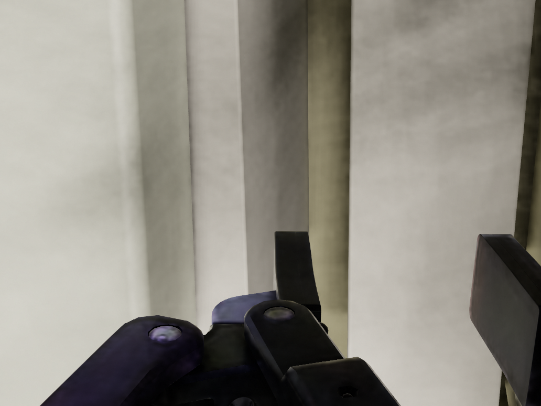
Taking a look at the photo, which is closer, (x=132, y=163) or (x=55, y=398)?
(x=55, y=398)

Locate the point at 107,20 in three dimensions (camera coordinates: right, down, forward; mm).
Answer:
(-49, -54, 229)

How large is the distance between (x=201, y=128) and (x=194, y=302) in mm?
73

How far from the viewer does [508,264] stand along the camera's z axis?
0.153 metres

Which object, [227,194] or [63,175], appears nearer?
[63,175]

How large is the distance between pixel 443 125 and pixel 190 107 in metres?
0.096

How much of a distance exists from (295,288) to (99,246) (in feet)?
0.422

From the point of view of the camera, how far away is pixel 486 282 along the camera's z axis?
165mm

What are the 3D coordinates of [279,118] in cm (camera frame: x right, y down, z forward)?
(0.4, -4.1, 37.0)

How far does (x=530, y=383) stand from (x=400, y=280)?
6.34 inches

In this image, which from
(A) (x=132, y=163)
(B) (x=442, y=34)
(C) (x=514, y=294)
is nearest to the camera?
(C) (x=514, y=294)

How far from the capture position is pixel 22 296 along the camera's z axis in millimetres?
266

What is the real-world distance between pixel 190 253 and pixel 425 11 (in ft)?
0.421

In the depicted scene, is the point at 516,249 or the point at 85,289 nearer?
the point at 516,249

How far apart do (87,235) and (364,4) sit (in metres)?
0.125

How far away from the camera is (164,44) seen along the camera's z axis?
26.1cm

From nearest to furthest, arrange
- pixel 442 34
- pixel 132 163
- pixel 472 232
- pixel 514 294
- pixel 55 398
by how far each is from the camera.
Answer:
pixel 55 398, pixel 514 294, pixel 132 163, pixel 442 34, pixel 472 232

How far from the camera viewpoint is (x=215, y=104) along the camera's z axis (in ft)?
0.967

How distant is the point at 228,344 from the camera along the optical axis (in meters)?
0.127

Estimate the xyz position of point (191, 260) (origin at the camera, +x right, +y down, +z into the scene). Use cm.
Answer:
(-3.2, 2.3, 30.9)

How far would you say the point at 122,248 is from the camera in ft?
0.828

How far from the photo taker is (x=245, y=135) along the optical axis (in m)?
0.301

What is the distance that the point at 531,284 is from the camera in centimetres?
14.4
